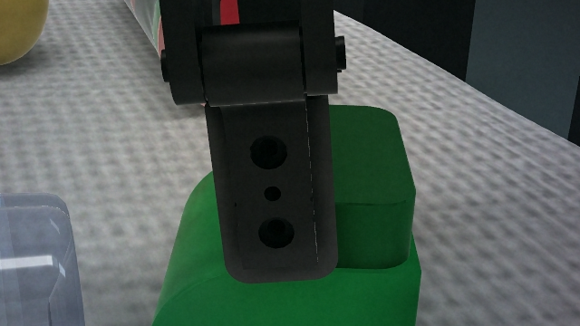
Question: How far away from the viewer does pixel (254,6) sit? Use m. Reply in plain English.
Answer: About 0.232 m.

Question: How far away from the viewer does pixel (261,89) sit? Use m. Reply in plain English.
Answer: About 0.119 m.

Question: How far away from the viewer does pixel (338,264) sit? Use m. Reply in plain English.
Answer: About 0.183 m.

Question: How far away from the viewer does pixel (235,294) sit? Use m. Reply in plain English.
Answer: About 0.184 m.

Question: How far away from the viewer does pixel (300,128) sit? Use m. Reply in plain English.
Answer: About 0.140 m.

